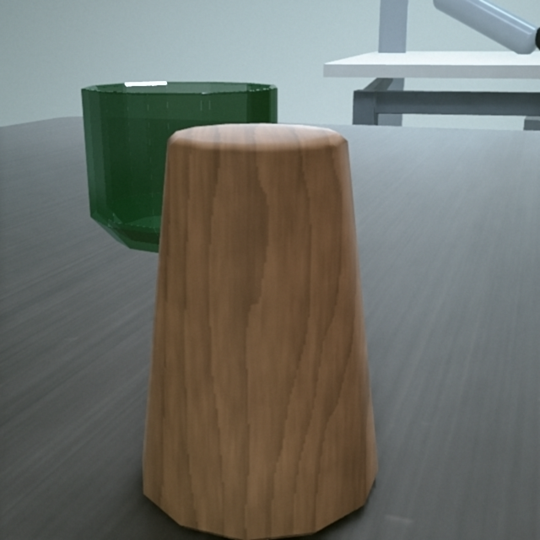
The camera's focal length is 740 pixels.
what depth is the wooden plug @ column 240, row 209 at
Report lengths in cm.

roughly 8.3 cm

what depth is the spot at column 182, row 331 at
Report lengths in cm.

roughly 8.9 cm

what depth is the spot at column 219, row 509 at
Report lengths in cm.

roughly 9.0 cm

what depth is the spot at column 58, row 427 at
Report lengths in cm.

roughly 11.9 cm

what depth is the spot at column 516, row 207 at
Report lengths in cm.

roughly 27.7 cm

